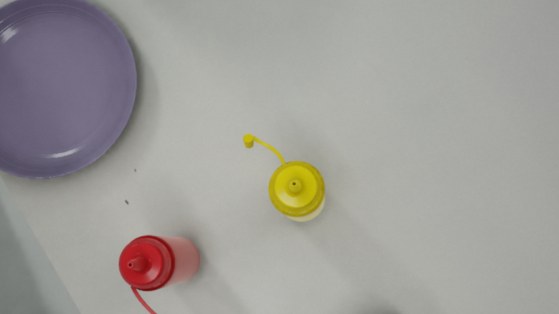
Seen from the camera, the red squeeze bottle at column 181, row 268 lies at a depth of 64.6cm.
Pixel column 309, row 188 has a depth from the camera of 59.4cm.
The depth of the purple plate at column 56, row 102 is 77.0cm.
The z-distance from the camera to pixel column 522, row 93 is 74.5cm.
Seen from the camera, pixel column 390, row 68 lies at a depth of 75.6cm.
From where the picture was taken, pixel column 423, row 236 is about 73.4cm away.
